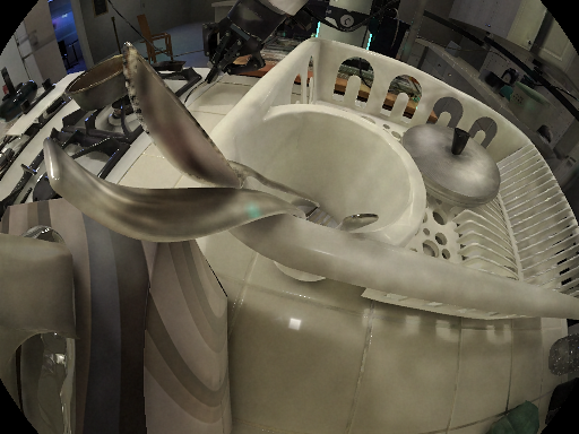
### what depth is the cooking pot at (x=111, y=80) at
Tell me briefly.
About 249 mm.

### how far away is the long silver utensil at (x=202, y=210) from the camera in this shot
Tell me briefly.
Around 46 mm.

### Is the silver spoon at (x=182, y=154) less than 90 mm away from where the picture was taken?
yes

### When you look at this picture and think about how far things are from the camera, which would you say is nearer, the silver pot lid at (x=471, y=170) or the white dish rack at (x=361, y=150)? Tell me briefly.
It's the white dish rack.

